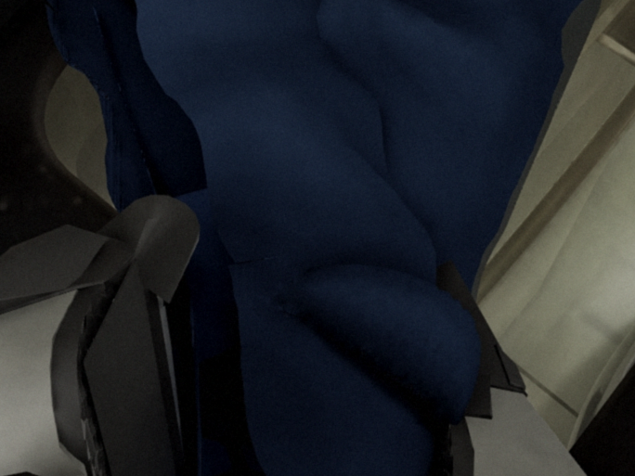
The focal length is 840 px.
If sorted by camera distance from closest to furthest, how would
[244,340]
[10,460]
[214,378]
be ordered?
[10,460]
[244,340]
[214,378]

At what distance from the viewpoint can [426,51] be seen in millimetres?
137

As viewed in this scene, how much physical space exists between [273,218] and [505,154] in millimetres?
50

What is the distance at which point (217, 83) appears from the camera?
11.9cm

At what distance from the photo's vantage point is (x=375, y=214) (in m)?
0.118

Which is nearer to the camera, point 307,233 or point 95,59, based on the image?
point 307,233

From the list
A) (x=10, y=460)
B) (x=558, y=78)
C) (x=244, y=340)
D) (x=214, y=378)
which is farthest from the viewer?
(x=558, y=78)

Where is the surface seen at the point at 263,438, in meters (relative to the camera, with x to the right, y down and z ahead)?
(-0.007, 0.025, 0.104)

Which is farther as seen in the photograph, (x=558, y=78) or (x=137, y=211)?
(x=558, y=78)

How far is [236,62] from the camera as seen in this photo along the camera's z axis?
0.397 ft

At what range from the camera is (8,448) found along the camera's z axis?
83 mm

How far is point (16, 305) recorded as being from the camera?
8.9cm

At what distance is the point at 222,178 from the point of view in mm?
116

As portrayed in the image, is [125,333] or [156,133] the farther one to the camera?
[156,133]

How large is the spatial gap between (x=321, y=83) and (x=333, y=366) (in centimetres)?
4.3

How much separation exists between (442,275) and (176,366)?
0.139 ft

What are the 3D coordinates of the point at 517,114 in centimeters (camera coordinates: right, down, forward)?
(3.4, -2.1, 14.4)

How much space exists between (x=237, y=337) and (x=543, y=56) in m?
0.073

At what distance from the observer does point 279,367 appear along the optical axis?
0.106 metres

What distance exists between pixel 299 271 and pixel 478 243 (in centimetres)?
4.5

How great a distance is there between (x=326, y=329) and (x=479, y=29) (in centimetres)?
6.4

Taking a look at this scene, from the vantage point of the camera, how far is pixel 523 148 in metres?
0.150

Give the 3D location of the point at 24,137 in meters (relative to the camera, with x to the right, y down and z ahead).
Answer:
(-0.058, -0.020, 0.167)
